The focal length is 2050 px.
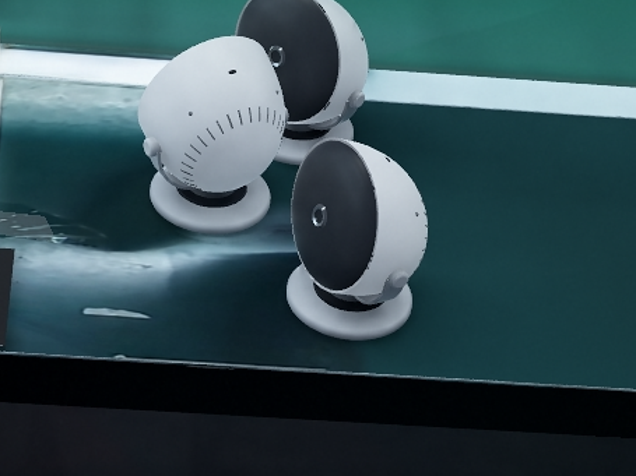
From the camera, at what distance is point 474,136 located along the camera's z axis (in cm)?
176.5

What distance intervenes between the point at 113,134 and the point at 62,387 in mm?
278

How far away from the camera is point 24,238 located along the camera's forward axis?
158.7cm

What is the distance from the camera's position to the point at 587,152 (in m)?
1.76

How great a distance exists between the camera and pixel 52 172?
1656mm

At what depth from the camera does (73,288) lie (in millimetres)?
1548

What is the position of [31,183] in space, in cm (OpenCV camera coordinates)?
(-22.9, -4.4, 164.1)

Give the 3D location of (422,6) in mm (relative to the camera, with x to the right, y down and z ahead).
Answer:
(98, -217, 1922)

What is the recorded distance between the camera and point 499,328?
156.9 cm

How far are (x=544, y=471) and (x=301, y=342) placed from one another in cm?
108.6

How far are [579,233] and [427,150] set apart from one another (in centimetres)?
15.5

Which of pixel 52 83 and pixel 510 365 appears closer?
pixel 510 365

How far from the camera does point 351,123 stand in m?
1.75

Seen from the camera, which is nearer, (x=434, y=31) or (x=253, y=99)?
(x=253, y=99)

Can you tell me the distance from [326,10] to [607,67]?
355 mm

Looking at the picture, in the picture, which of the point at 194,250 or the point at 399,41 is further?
the point at 399,41

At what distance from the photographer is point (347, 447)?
2.55m
